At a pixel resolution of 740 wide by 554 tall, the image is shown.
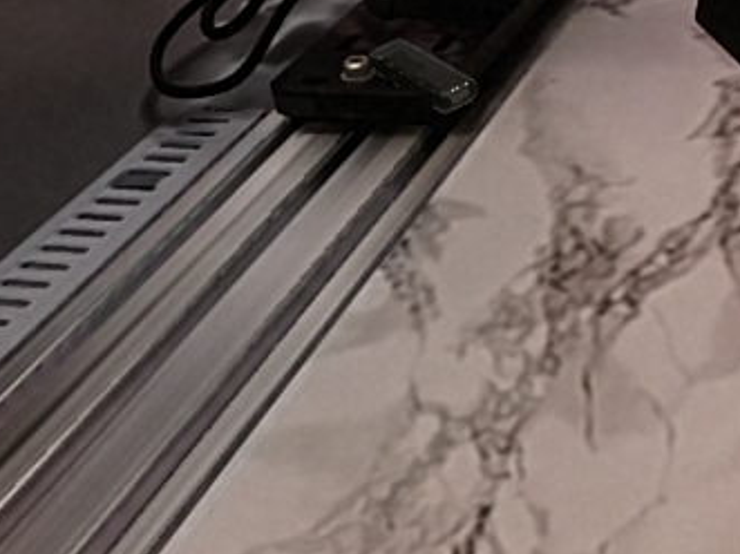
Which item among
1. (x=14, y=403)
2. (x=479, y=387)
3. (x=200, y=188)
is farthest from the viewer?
(x=200, y=188)

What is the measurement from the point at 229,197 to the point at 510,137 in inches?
4.00

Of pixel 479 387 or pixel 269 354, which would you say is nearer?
pixel 479 387

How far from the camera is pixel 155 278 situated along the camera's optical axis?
46.8cm

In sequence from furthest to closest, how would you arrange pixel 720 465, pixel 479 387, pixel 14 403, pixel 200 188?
pixel 200 188, pixel 14 403, pixel 479 387, pixel 720 465

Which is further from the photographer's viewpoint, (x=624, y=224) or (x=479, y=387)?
(x=624, y=224)

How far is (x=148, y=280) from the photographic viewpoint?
0.467 metres

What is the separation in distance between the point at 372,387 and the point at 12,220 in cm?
18.5

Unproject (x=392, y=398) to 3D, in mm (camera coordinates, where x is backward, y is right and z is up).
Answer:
(-388, 6, -32)

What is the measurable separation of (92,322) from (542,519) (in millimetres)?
182

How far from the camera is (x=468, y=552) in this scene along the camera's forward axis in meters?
0.332

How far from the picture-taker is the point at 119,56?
2.122ft

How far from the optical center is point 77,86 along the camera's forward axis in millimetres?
625

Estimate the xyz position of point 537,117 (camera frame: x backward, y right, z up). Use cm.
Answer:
(-52.3, 5.9, 5.7)

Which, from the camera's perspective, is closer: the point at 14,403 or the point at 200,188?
the point at 14,403

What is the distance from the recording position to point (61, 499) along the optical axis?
0.376 meters

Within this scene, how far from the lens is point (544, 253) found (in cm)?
43.9

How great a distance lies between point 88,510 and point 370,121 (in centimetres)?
21.8

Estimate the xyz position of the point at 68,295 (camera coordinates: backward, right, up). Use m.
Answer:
(-0.463, -0.093, -0.006)

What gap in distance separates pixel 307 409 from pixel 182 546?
56mm

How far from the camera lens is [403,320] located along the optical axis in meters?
0.420

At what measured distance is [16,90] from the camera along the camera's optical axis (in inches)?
24.87

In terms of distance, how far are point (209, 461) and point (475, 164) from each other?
0.165 meters
